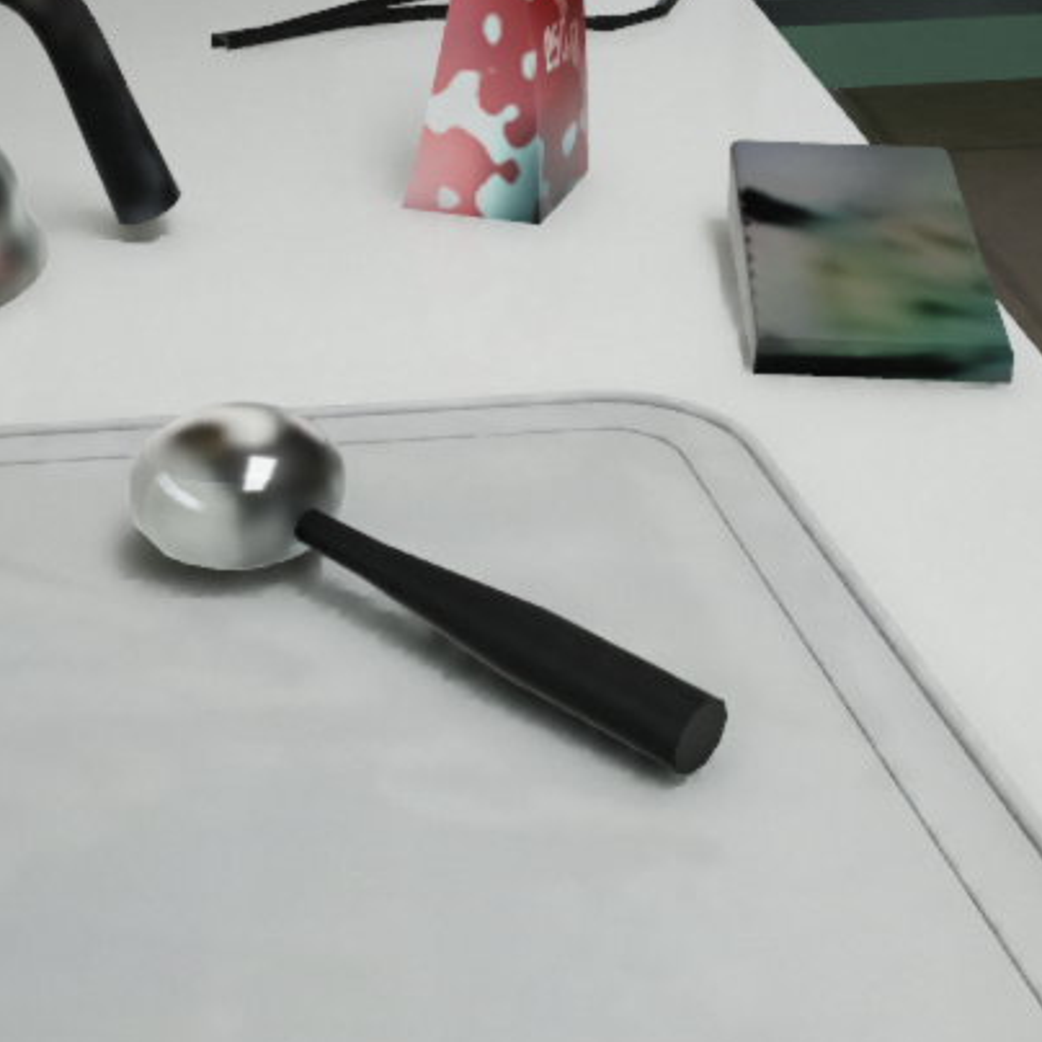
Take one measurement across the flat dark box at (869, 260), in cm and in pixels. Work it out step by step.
Actual size ≈ 7.6 cm
Opposite edges: (735, 256), (985, 265)
Size in pixels = √((985 - 735)² + (265 - 256)²) = 250 px
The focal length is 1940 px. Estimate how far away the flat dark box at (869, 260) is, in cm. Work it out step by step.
Depth = focal length × actual size / size in pixels = 1940 × 7.6 / 250 = 59.0 cm
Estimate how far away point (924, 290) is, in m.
0.590
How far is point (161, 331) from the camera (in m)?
0.634
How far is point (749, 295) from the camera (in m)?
0.602
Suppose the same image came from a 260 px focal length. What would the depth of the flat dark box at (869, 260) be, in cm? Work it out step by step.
Depth = focal length × actual size / size in pixels = 260 × 7.6 / 250 = 7.9 cm
